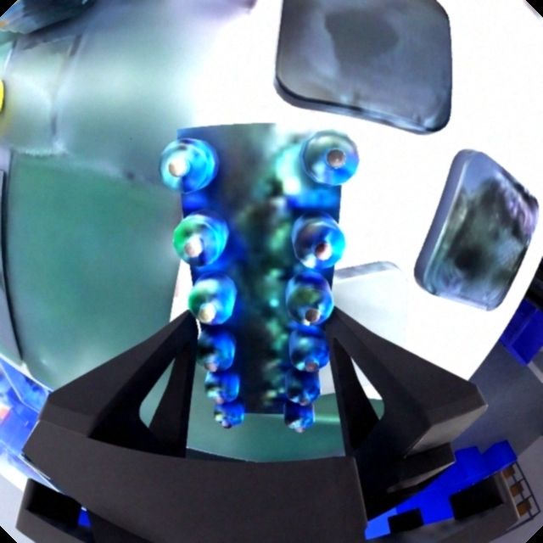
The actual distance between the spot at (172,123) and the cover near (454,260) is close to 0.220 m.
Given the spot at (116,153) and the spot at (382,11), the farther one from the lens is the spot at (116,153).
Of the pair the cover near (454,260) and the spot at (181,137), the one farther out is the cover near (454,260).
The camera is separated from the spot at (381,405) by 0.250 m.
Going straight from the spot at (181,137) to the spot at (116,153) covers 0.106 m.
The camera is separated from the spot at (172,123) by 0.141 m.
